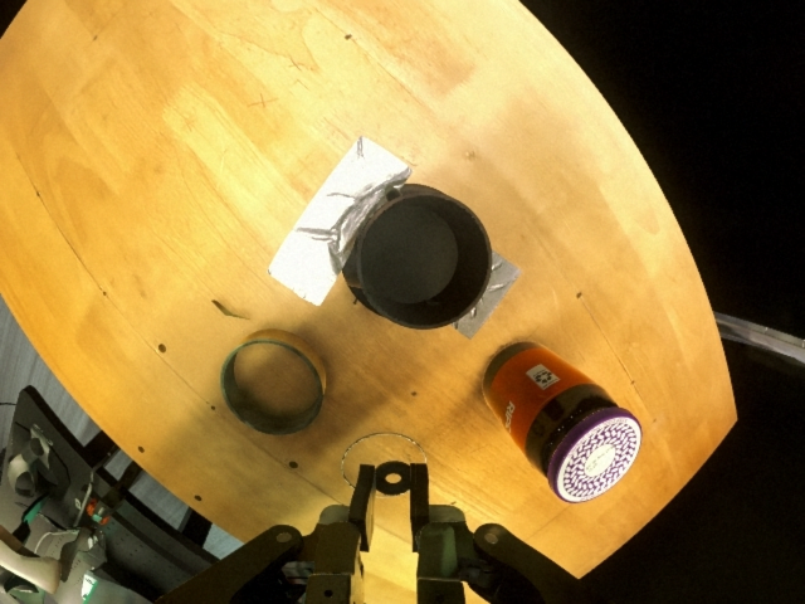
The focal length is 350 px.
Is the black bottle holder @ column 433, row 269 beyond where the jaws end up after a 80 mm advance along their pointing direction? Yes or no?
Yes

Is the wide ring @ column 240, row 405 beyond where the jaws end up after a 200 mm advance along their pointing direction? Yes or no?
No

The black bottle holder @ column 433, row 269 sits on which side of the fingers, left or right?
Right

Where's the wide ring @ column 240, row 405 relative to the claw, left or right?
Left

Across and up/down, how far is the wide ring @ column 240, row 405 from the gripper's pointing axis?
Left by 129 mm, down by 27 mm

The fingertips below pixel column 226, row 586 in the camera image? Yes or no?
No

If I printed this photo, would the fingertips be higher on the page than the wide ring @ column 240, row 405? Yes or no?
No

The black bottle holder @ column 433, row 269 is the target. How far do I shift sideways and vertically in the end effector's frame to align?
Right by 27 mm, up by 79 mm

